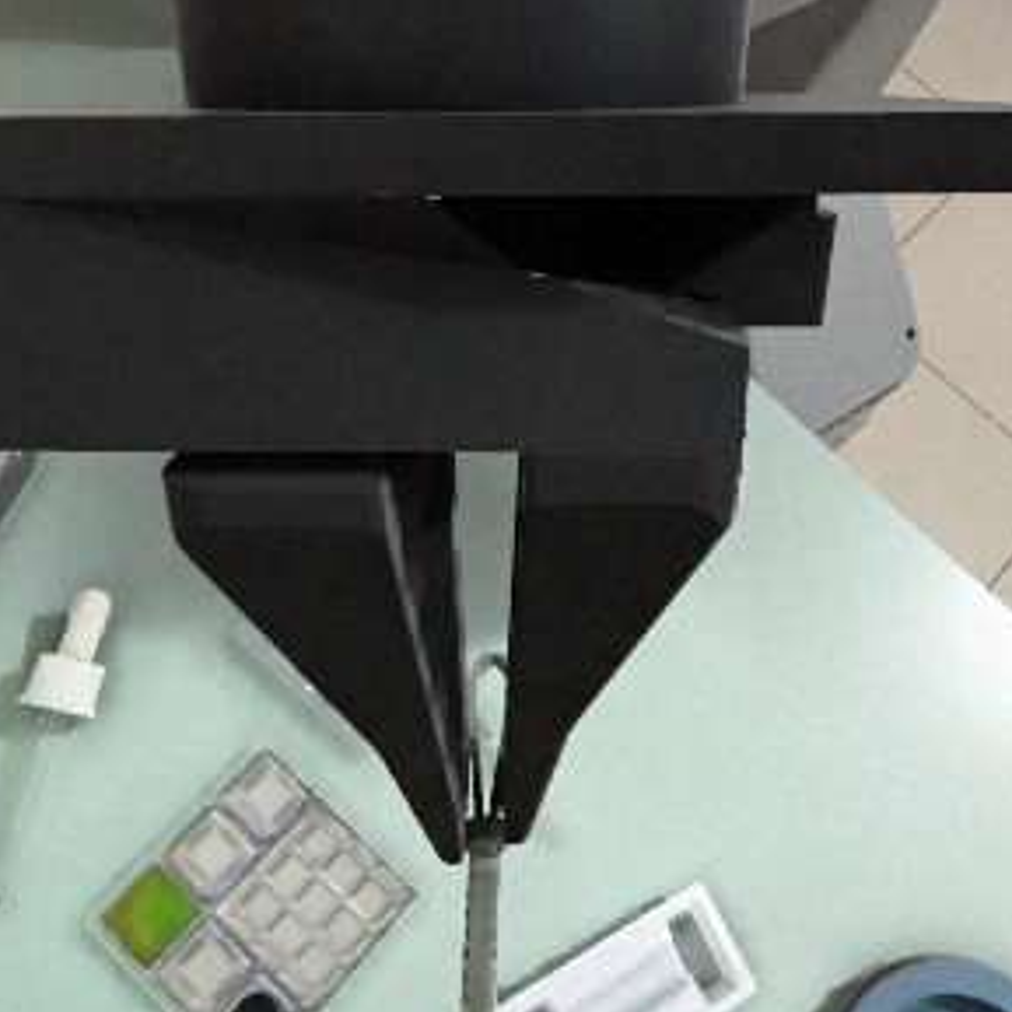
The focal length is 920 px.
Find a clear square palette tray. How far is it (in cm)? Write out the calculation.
Pixel: (313, 908)
Edge pixels: (172, 830), (343, 995)
Apparent span = sqrt((343 - 172)**2 + (995 - 830)**2) = 238 px
True span ~ 7.6 cm
Distance = focal length * true span / apparent span = 920 * 7.6 / 238 = 29.4 cm
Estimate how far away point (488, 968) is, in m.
0.120
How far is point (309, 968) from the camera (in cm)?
29.3
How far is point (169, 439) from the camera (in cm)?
8.0
